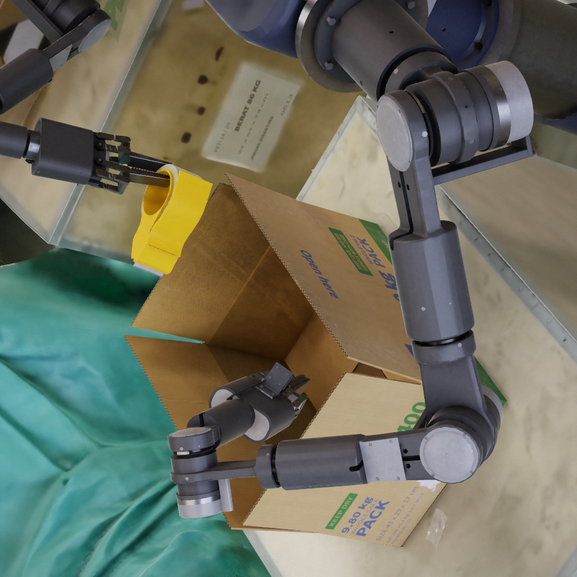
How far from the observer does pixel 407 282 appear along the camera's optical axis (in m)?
2.461

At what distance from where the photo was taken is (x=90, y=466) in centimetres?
377.8

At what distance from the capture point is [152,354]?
3283 mm

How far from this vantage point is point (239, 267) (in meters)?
3.307

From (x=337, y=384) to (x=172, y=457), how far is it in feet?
1.208

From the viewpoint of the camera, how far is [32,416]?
384.9 centimetres

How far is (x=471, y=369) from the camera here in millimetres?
2502

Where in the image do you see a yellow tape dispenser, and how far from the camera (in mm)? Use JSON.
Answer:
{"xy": [163, 239], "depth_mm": 3130}

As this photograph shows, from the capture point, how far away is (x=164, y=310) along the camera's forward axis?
329.5 cm

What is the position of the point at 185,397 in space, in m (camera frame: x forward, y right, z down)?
(3.221, -0.156, 0.164)

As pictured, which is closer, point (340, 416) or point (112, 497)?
point (340, 416)

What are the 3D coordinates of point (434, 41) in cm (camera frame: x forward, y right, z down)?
(251.8, 17.1, -29.1)

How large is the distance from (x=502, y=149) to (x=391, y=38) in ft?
0.603

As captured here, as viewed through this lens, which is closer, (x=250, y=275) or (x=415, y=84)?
(x=415, y=84)

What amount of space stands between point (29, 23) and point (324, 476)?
1.871m

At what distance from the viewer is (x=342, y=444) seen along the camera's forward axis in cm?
250.7

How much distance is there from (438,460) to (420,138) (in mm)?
377
